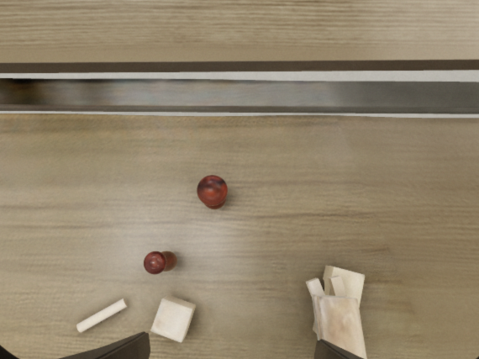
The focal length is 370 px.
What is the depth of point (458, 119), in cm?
38.7
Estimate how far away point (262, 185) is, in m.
0.38
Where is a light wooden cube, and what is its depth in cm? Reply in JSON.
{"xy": [167, 314], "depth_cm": 32.2}
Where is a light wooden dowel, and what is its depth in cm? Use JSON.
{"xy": [107, 314], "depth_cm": 34.3}
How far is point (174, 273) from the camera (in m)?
0.36
